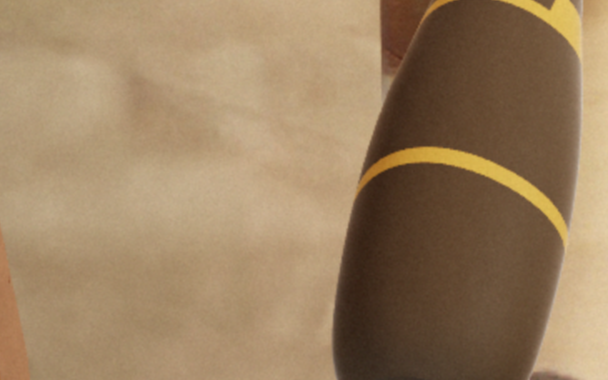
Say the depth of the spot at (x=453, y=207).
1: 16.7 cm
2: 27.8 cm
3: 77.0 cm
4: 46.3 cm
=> 4
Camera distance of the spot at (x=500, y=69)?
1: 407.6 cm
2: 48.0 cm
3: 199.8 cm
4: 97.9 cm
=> 2
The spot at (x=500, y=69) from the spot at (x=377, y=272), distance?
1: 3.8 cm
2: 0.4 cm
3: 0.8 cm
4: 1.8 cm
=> 1
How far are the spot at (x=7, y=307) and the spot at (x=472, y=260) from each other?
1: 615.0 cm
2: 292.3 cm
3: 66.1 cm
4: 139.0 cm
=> 3
